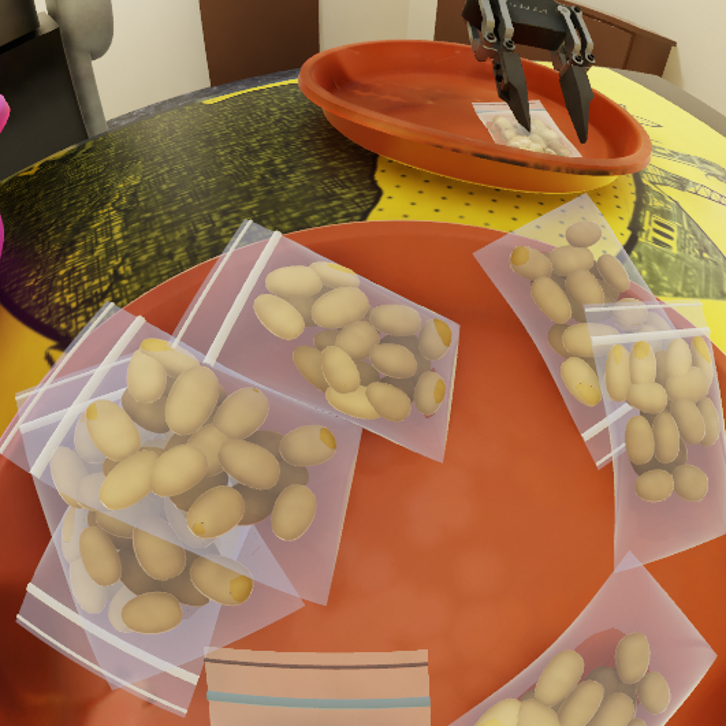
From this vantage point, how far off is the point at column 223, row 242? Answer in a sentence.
In camera coordinates, the point at column 223, row 242 has a depth of 167 mm.
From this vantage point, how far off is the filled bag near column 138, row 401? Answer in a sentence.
In camera coordinates, the filled bag near column 138, row 401 has a depth of 80 mm.
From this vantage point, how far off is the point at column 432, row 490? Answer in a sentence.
In camera coordinates, the point at column 432, row 490 has a depth of 108 mm.
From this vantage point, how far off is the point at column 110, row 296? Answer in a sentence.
In camera coordinates, the point at column 110, row 296 has a depth of 149 mm.
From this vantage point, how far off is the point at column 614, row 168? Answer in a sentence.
In camera coordinates, the point at column 614, row 168 has a depth of 170 mm.
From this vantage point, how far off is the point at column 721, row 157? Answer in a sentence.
In camera coordinates, the point at column 721, row 157 has a depth of 298 mm.
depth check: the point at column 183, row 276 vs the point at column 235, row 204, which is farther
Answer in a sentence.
Between the point at column 183, row 276 and the point at column 235, row 204, the one lying at greater depth is the point at column 235, row 204.
